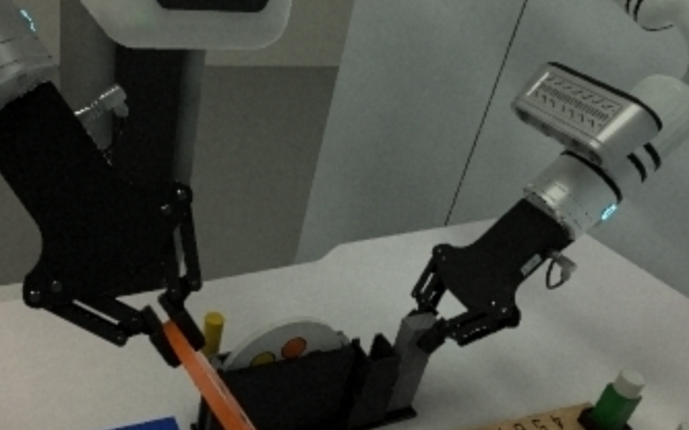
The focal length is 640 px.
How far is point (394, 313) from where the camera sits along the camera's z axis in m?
0.707

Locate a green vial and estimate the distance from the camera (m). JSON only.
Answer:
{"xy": [605, 412], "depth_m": 0.597}

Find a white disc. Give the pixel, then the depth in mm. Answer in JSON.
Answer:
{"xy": [284, 344], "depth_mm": 476}

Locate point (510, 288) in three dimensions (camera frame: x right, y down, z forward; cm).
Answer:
(12.6, 5.7, 52.8)

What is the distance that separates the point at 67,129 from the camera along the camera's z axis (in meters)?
0.279

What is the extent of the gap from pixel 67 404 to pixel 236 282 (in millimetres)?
232

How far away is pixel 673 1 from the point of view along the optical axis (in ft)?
1.777

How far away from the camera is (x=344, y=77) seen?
1.378 metres

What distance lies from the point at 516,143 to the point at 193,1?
623mm

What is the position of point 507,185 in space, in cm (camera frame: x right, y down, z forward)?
(25.7, -4.9, 108.6)

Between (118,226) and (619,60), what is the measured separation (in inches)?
31.95

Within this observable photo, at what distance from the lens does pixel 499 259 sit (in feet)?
1.747

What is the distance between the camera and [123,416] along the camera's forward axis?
0.500 m

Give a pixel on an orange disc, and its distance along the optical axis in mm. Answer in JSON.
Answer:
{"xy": [232, 426], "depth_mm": 257}

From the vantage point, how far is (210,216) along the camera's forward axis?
2.203m

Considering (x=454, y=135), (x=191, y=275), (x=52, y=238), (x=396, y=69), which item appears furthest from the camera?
(x=396, y=69)

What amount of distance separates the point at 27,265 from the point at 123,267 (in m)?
1.674

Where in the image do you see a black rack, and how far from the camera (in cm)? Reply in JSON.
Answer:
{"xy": [340, 381], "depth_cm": 52.3}

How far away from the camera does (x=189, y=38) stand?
0.629 meters

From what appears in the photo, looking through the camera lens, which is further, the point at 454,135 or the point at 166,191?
the point at 454,135

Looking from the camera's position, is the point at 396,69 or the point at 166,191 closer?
the point at 166,191
